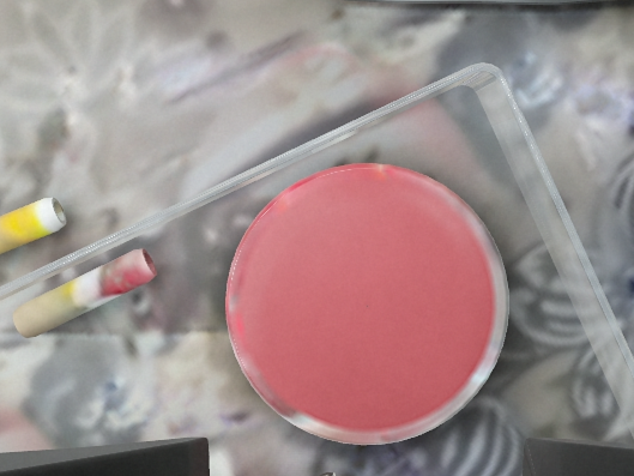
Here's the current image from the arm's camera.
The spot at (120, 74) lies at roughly 14.7 centimetres from the camera.
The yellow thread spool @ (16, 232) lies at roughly 14.2 centimetres from the camera.
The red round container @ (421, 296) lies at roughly 14.1 centimetres from the camera.
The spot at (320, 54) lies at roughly 14.6 centimetres from the camera.
